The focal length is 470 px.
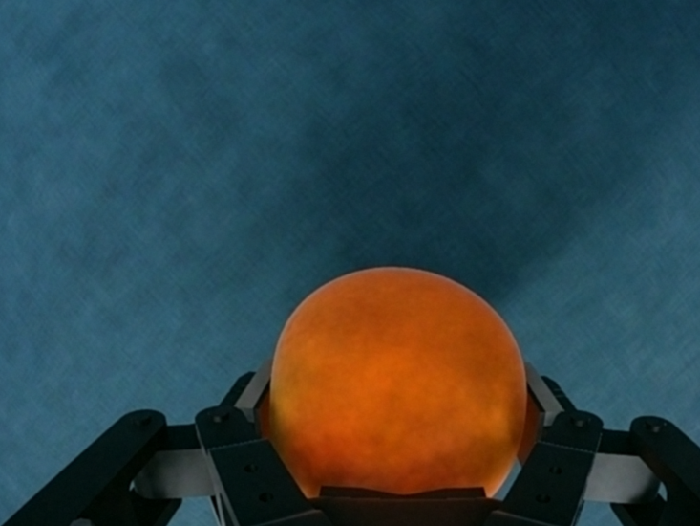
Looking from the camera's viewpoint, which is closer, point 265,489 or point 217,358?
point 265,489

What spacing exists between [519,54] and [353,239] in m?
0.105

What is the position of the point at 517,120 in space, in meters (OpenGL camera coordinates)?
(0.068, 0.058, -0.180)

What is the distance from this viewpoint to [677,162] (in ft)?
0.582

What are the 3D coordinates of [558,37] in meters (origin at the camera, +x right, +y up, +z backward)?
(0.087, 0.096, -0.172)

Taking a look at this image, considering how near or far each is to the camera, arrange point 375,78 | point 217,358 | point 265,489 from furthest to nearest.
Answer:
point 217,358 > point 375,78 > point 265,489

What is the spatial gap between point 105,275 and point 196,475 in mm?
138

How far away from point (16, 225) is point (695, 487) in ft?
0.923

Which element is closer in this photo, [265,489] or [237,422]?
[265,489]

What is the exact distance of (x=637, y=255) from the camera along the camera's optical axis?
0.614 ft

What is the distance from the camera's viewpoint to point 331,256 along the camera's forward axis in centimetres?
19.6

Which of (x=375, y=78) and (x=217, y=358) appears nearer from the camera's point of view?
(x=375, y=78)

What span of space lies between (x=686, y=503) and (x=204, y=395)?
0.198 metres

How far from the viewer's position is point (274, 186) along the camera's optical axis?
192mm

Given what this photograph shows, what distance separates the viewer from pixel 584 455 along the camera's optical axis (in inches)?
3.02

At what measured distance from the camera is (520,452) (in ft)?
0.393

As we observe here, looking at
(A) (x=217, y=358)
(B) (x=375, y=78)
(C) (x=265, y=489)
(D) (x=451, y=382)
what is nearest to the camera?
(C) (x=265, y=489)

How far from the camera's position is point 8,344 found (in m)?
0.217

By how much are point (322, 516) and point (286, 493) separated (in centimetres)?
1.1

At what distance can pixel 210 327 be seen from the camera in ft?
0.675

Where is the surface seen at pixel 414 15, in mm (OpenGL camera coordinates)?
(25, 101, -175)

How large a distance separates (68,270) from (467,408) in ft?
0.651

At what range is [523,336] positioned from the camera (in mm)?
197
